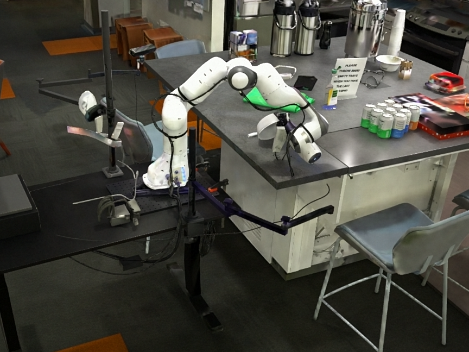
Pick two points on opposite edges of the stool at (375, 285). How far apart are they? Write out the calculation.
True size: about 61.1 cm
Endpoints: (325, 275), (446, 300)
Size in the image = sqrt((446 - 325)^2 + (300 - 275)^2) = 124 px
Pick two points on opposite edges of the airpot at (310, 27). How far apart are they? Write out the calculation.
True size: about 15.8 cm
Endpoints: (296, 26), (318, 29)
Size in the image = sqrt((318 - 296)^2 + (29 - 26)^2) = 22 px
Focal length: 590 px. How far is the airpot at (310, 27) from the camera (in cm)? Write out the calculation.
Depth = focal length * true size / size in the image = 590 * 15.8 / 22 = 423.7 cm
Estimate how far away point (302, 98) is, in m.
2.492
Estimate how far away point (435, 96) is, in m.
3.475
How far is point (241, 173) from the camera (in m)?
3.768
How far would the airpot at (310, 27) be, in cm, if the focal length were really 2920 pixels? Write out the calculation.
Depth = focal length * true size / size in the image = 2920 * 15.8 / 22 = 2097.1 cm
